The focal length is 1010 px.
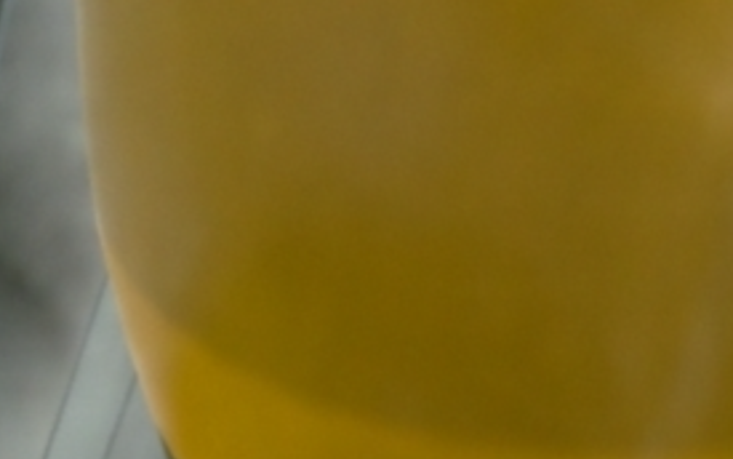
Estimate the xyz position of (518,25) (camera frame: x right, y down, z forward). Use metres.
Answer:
(0.005, -0.007, 0.034)

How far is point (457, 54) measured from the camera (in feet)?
0.12

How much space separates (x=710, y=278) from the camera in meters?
0.04

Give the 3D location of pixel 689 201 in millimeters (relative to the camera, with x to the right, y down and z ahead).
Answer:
(12, -1, 35)

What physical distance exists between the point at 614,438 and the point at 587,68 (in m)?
0.01

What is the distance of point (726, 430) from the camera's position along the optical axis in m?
0.04

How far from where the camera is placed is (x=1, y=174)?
0.10 m

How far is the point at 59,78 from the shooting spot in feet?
0.33

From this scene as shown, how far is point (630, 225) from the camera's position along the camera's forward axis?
0.116 ft

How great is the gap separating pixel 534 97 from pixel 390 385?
14 millimetres

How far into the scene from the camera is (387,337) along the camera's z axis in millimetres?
41

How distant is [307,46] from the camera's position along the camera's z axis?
0.04m

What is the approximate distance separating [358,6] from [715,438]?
0.02 meters

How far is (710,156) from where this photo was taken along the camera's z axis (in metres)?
0.03

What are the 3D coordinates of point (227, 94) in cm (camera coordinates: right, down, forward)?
(-0.5, -0.5, 4.1)
